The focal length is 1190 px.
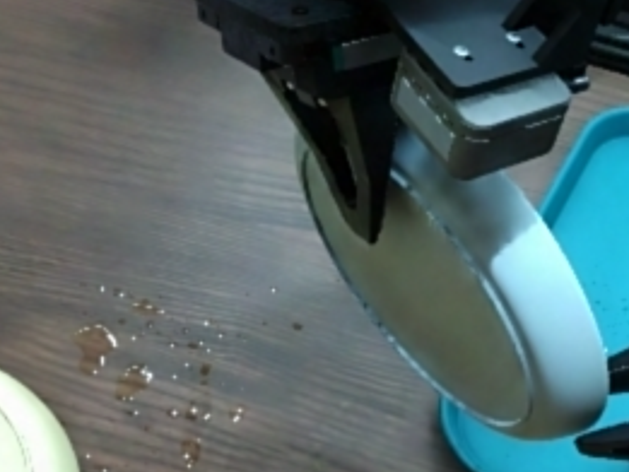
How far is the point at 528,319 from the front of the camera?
42.2 cm

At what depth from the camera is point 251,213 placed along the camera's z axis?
706 millimetres

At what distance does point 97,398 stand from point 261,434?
0.272 ft

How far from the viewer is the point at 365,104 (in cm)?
40.6

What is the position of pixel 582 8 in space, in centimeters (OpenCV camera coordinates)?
(7.9, -6.8, 35.2)

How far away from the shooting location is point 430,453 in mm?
619

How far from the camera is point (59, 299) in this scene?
66.3cm

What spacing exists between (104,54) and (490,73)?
454 mm

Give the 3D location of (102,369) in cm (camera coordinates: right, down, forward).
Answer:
(-10.6, 6.9, 64.0)

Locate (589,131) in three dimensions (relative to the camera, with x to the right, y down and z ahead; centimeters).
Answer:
(17.1, -6.7, 73.9)

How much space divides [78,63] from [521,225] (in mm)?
419

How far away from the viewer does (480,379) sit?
1.628ft

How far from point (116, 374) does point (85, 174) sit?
0.132 meters

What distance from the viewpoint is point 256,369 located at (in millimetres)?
644

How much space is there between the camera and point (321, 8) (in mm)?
398

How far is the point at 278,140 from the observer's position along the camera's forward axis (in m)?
0.740
